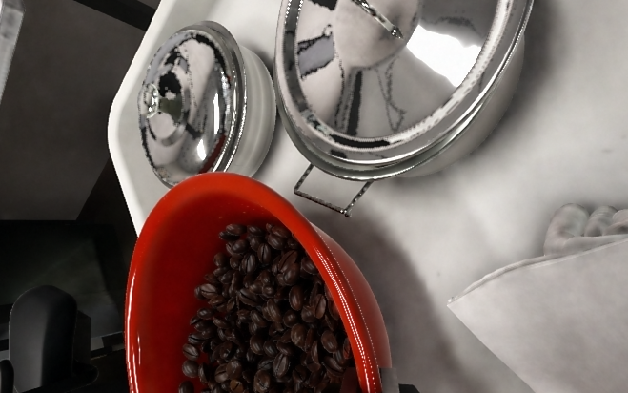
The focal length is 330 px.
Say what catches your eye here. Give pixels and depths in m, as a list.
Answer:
- steel lidded pot [434, 161]: 0.115 m
- knobbed steel lid [201, 86]: 0.191 m

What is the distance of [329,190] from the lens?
17.5 centimetres

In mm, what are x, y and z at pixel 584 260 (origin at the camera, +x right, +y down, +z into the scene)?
(52, 12, 53)

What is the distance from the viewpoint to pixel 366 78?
11.5 cm

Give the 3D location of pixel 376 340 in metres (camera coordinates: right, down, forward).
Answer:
(0.023, 0.051, 0.110)

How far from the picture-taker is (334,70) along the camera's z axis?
126 mm

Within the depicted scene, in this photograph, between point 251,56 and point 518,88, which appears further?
point 251,56

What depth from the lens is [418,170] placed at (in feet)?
0.400

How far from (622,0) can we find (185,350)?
0.246 metres

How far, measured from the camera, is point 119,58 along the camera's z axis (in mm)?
1727

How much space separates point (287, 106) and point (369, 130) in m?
0.041

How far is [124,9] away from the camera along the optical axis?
1233mm

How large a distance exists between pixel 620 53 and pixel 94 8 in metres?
1.420

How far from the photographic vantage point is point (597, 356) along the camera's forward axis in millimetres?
58

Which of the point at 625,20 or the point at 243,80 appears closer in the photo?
the point at 625,20

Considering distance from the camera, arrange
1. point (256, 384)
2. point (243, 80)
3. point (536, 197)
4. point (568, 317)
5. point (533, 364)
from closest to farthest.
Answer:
point (568, 317) → point (533, 364) → point (536, 197) → point (256, 384) → point (243, 80)

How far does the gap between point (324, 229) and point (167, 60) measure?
0.424ft

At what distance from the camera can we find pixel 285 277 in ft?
0.490
